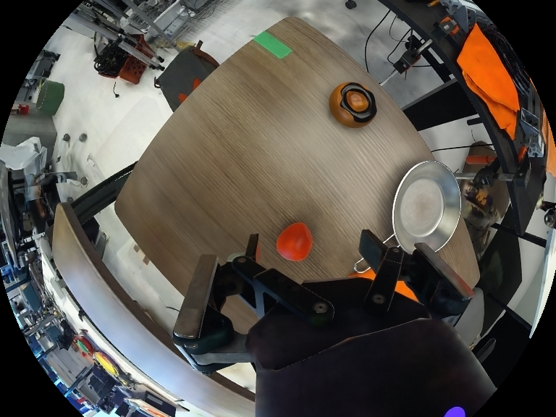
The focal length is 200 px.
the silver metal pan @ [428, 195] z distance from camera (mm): 230
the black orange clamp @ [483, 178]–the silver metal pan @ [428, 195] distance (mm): 172
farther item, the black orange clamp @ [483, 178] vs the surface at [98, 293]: black orange clamp @ [483, 178]
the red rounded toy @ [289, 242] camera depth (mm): 219
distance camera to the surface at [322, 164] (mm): 237
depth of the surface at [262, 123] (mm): 232
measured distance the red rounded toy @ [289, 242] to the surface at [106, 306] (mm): 246
